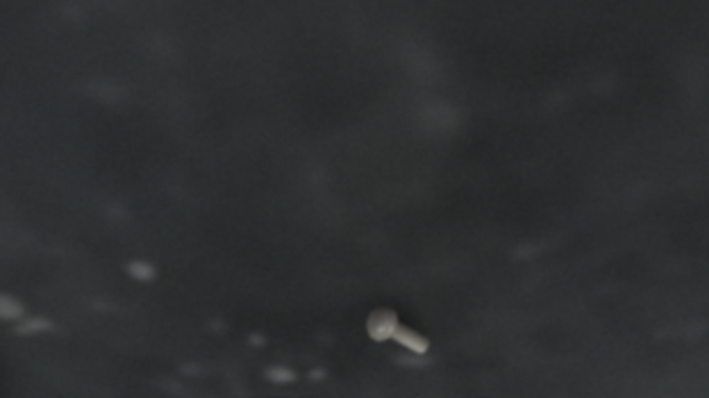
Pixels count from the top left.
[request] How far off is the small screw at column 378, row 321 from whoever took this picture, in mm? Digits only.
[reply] 114
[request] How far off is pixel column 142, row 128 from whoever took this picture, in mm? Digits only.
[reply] 100
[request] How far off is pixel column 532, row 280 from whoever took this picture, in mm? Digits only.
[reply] 114
